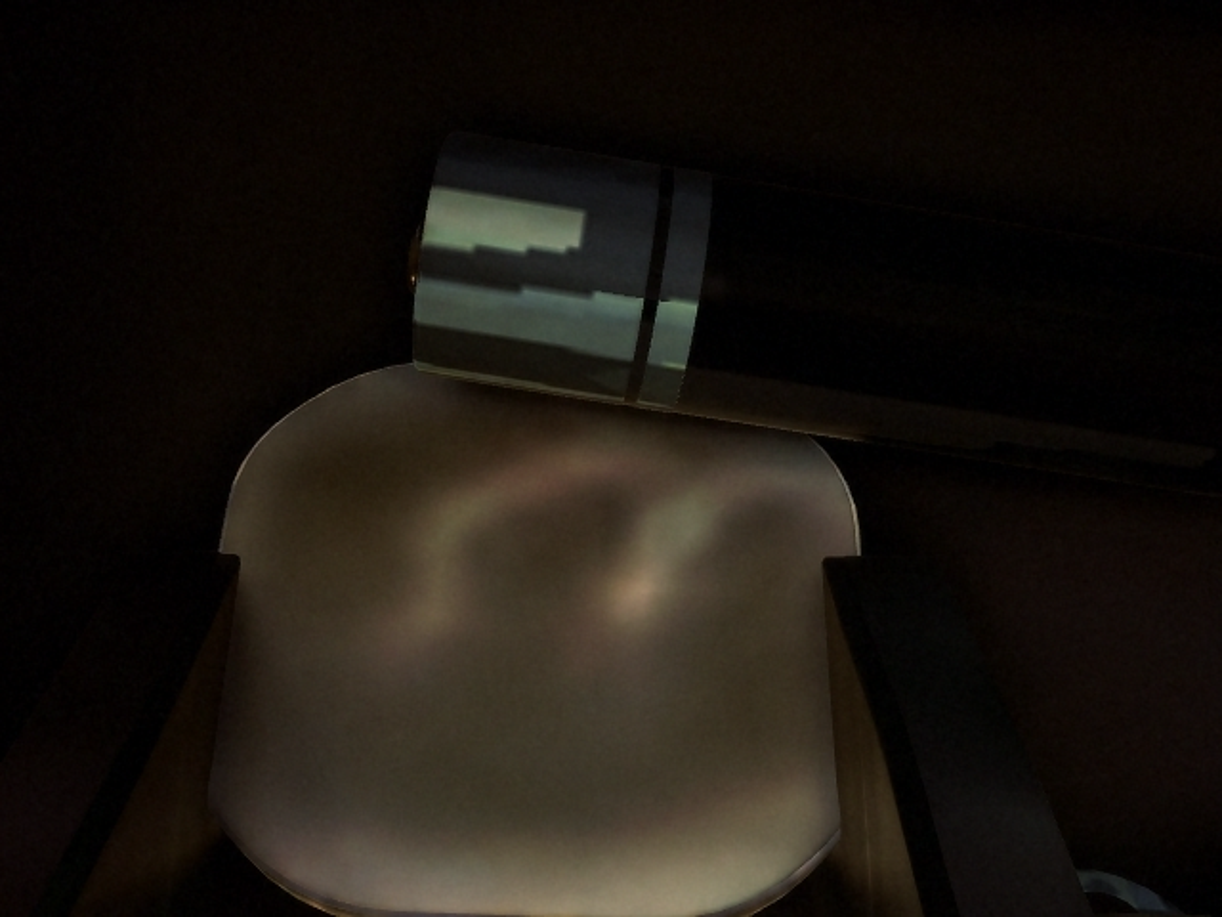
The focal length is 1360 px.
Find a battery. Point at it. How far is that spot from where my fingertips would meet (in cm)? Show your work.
Where the fingertips would meet: pixel (545, 684), depth ~ 8.6 cm
Battery: pixel (573, 298), depth ~ 7.3 cm
Ahead = object depth - fingertip depth = 7.3 - 8.6 = -1.3 cm
Right of the fingertips ~ 0.2 cm
Down from the fingertips ~ -2.3 cm
Distance = sqrt(ahead**2 + right**2 + down**2) = sqrt((-1.3)**2 + 0.2**2 + (-2.3)**2) = 2.6 cm
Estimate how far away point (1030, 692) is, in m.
0.096
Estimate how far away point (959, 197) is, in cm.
8.6
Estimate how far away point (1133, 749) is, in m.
0.098
